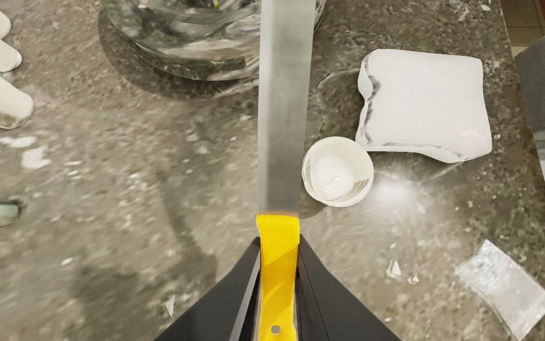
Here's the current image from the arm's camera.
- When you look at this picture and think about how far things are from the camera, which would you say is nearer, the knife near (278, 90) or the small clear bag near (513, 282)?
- the knife
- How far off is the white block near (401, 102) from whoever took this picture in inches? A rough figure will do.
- about 9 in
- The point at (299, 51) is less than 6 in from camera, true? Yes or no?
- yes
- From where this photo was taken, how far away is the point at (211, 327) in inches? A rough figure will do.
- about 2 in
